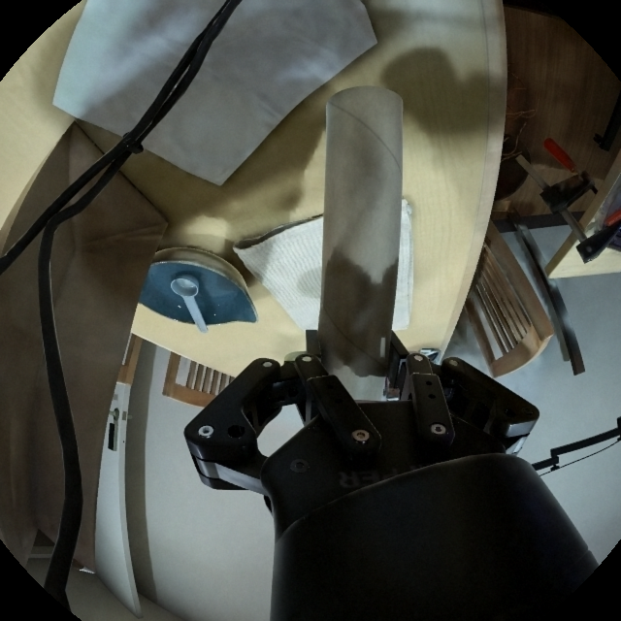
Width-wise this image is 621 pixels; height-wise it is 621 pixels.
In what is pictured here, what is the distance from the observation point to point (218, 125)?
6.85 inches

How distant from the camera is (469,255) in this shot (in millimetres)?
339

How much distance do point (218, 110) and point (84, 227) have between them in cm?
16.3

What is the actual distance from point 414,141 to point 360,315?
0.181 metres

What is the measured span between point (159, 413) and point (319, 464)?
5.832 ft

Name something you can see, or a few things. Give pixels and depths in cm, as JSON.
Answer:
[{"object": "wooden chair", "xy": [491, 278], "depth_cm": 68.3}, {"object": "cardboard tube", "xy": [341, 336], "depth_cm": 13.3}, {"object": "measuring spoon", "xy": [184, 288], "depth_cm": 36.9}]

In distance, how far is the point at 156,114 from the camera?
0.071 metres

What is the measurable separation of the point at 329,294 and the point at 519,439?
4.41 inches

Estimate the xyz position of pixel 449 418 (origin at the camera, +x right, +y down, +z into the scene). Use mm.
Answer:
(46, 36, 75)

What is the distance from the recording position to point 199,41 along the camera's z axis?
0.054 metres

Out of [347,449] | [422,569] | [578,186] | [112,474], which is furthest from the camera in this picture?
[112,474]

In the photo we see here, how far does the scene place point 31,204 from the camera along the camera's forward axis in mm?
106

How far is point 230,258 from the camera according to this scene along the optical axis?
0.340 meters

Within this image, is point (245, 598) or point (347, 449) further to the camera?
point (245, 598)

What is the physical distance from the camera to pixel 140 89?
126 mm

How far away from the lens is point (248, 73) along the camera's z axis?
5.32 inches

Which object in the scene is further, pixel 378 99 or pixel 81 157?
pixel 81 157

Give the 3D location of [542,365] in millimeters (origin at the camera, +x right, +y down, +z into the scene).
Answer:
(1043, 246, 853)
